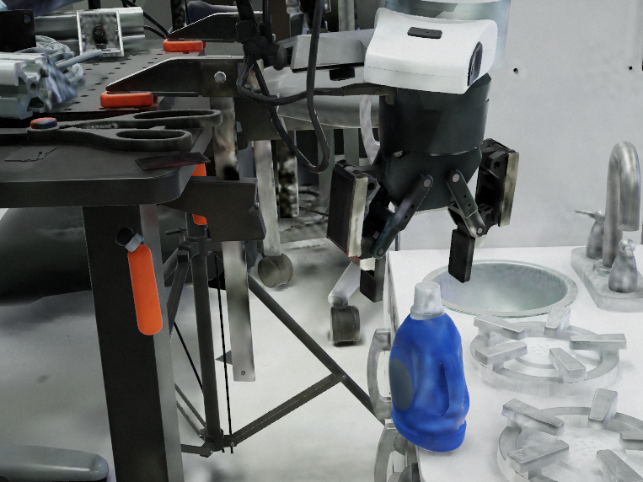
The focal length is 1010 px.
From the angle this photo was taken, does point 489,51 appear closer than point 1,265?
Yes

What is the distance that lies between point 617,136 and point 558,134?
6.8cm

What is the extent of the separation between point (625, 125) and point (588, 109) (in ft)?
0.158

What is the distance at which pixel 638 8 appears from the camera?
111.3 centimetres

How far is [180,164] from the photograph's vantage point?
23.92 inches

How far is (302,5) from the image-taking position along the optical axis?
2.526 meters

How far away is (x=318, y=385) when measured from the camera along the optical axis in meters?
1.563

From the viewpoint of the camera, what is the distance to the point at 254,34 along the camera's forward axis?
0.710 meters

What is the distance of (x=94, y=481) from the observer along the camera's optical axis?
156.3 centimetres

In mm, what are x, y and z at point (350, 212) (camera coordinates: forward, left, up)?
(687, -19, 19)

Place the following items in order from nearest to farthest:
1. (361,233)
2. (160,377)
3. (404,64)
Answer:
(404,64)
(361,233)
(160,377)

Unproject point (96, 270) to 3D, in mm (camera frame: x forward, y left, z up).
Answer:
(878, 195, -26)

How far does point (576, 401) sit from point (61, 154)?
0.465 meters

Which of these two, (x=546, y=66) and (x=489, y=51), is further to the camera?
(x=546, y=66)

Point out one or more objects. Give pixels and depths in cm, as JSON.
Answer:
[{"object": "black scissors", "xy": [136, 126], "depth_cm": 69.4}, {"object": "blue bottle", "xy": [436, 383], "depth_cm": 75.5}, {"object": "faucet spout", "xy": [628, 166], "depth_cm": 96.7}, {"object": "grey chair", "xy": [345, 313], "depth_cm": 201.5}]

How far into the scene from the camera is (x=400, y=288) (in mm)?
1093

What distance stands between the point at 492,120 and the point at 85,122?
0.588m

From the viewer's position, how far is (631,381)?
34.38 inches
